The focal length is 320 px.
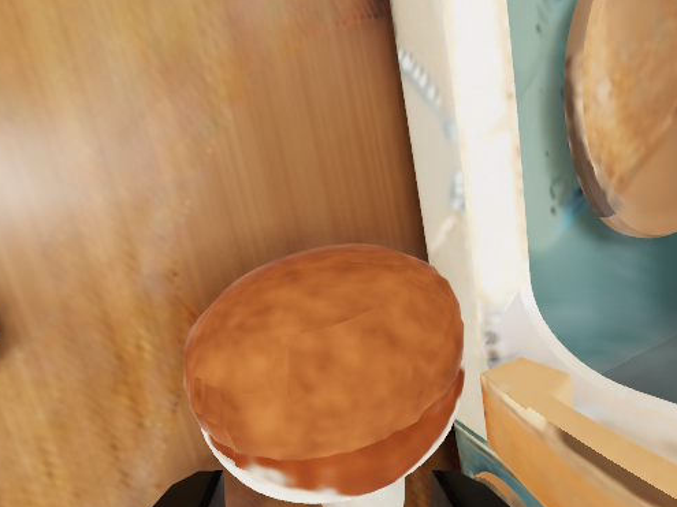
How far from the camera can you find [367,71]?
96mm

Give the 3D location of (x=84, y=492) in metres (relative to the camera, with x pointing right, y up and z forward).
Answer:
(-0.062, -0.058, 0.067)

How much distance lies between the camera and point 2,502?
6.1 cm

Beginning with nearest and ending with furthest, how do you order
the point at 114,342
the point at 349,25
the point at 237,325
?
the point at 237,325 → the point at 114,342 → the point at 349,25

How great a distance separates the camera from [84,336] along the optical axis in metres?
0.07

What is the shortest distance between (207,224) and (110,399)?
0.159 feet

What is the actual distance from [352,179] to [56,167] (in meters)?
0.07

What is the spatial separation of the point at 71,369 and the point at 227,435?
0.168 feet

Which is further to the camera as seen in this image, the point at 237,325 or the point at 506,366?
the point at 506,366

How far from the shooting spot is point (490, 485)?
87 mm

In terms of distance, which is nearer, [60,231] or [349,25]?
[60,231]

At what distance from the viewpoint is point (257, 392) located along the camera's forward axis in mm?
41

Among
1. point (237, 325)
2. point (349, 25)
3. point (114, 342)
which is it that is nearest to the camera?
point (237, 325)

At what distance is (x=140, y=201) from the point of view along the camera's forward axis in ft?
0.24

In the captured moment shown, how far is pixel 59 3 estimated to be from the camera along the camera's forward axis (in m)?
0.07

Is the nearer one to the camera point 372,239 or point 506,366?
point 506,366

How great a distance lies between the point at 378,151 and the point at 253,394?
0.08 m

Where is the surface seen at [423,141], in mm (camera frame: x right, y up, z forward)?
(22, 29, 91)

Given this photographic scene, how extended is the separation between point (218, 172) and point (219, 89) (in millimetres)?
20

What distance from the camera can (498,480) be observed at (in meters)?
0.09

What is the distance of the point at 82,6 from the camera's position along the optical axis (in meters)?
0.07

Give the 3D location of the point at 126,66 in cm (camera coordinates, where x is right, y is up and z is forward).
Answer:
(-4.8, 4.2, 7.2)
